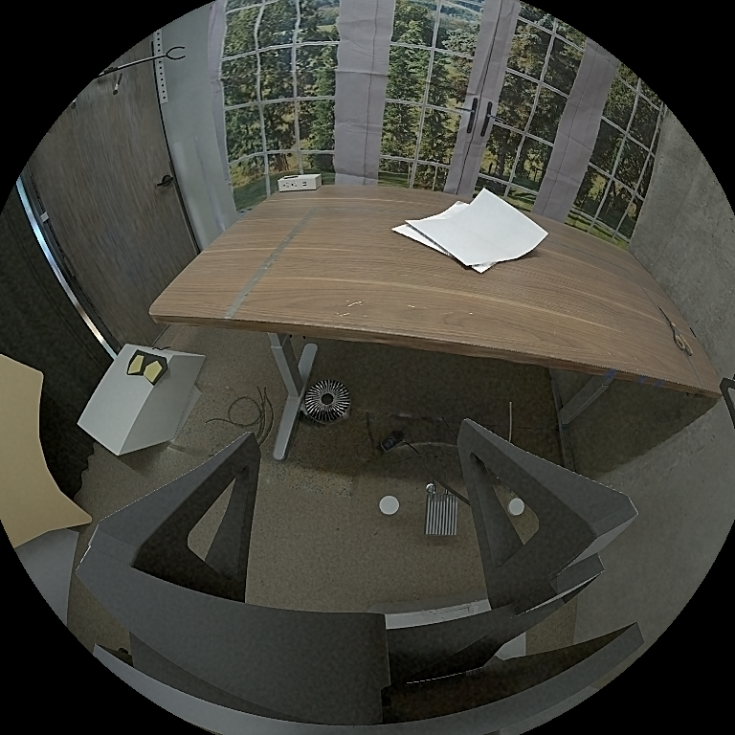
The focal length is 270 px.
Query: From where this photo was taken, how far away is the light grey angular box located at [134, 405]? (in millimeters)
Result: 910
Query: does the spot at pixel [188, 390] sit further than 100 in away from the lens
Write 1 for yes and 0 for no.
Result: 0
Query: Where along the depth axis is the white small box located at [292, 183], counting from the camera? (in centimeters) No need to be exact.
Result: 76
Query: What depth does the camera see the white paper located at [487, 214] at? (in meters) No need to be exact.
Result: 0.57
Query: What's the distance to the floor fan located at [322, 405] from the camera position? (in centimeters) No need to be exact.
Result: 118
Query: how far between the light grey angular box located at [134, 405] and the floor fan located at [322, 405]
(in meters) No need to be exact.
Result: 0.89
